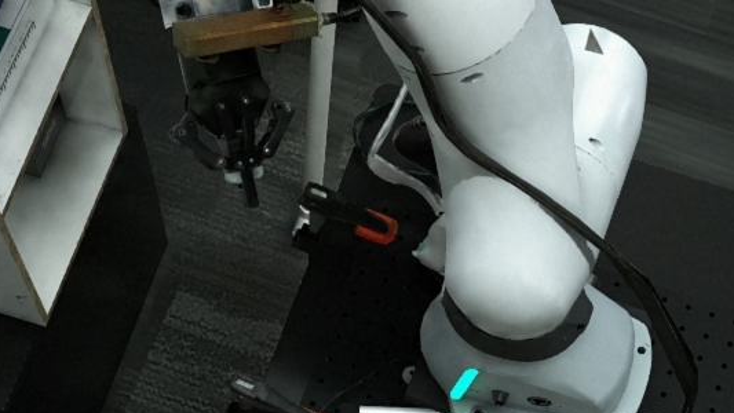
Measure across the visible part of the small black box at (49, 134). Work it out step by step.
Physical size ≈ 10.9 cm
Edge pixels: (32, 176), (63, 103)
Apparent size = √((63 − 32)² + (176 − 103)²) = 79 px
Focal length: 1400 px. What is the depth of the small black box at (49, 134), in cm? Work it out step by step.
Depth = focal length × physical size ÷ apparent size = 1400 × 10.9 ÷ 79 = 193.2 cm
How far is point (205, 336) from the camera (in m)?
2.38
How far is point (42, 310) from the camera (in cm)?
182.0
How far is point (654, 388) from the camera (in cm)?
141.0
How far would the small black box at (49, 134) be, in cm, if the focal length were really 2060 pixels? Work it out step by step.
Depth = focal length × physical size ÷ apparent size = 2060 × 10.9 ÷ 79 = 284.2 cm
